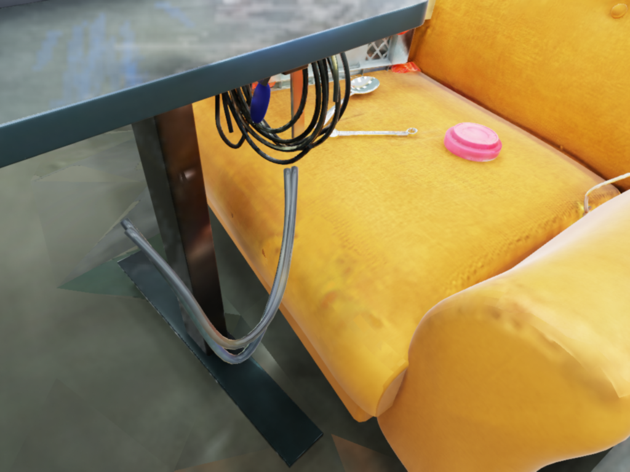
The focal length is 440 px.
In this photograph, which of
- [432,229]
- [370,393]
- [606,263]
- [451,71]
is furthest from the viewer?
[451,71]

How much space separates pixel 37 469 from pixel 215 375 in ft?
1.08

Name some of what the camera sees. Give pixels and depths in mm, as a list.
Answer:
- coiled cable (304, 152): 490 mm
- spoon (367, 84): 914 mm

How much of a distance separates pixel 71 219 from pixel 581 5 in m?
1.25

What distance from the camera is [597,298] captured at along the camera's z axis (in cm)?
34.3

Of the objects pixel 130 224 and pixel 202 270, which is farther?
pixel 202 270

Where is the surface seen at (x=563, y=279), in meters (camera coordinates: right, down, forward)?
(0.204, 0.036, 0.363)

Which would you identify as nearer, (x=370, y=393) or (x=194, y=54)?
(x=194, y=54)

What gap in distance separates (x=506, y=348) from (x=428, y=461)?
26.5 cm

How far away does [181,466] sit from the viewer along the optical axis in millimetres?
777

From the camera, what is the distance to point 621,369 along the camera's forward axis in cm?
30.6

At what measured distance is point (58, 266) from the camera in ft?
3.55

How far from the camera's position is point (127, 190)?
51.30 inches

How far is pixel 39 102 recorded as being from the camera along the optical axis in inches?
7.35

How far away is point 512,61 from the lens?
851 millimetres

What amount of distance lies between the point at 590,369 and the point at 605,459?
65.8cm

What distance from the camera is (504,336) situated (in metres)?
0.36

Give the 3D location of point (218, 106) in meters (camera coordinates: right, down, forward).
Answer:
(-0.118, -0.159, 0.544)
